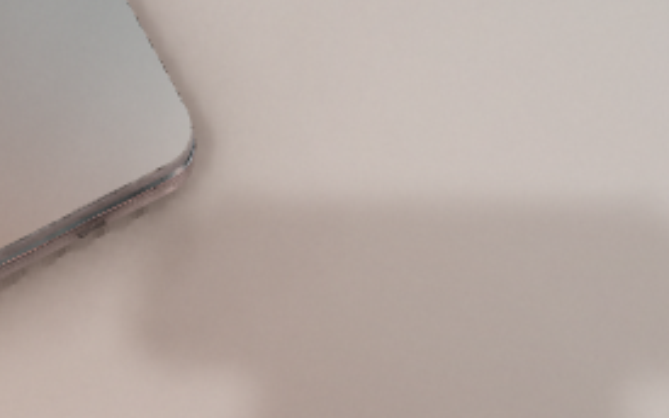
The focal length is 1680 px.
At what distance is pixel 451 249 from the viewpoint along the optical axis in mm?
263

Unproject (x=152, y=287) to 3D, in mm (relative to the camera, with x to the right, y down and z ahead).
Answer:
(-28, 12, 259)

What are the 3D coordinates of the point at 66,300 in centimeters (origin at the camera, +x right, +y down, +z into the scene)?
(-4.1, 1.4, 25.8)

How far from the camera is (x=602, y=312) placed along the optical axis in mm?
262

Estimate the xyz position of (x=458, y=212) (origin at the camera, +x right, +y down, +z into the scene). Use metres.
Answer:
(0.020, 0.001, 0.264)

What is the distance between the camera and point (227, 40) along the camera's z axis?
269 millimetres

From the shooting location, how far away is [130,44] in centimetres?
24.3

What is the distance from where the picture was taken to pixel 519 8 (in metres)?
0.27

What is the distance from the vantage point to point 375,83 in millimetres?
268

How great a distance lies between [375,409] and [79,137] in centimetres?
6.2

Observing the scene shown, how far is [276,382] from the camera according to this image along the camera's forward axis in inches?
10.09

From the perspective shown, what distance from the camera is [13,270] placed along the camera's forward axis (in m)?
0.25

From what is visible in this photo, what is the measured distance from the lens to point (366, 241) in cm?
26.2

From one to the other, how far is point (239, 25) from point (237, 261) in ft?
0.13
